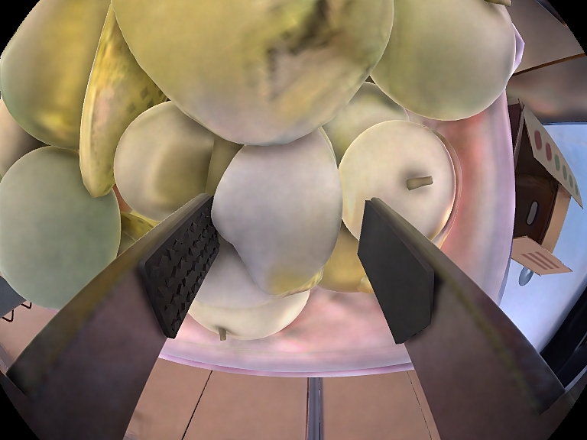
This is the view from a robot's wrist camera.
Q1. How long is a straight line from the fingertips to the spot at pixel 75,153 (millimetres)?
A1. 129 mm

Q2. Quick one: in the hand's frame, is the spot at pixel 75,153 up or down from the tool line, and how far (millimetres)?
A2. up by 39 mm

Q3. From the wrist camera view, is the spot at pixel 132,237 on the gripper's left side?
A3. yes

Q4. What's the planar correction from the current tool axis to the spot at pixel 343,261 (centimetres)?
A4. right by 3.4 cm / down by 4.2 cm

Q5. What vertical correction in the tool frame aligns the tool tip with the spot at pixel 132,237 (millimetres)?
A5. down by 23 mm

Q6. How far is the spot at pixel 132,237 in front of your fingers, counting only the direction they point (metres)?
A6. 0.030 m

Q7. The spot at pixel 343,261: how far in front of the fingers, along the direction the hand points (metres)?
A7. 0.039 m

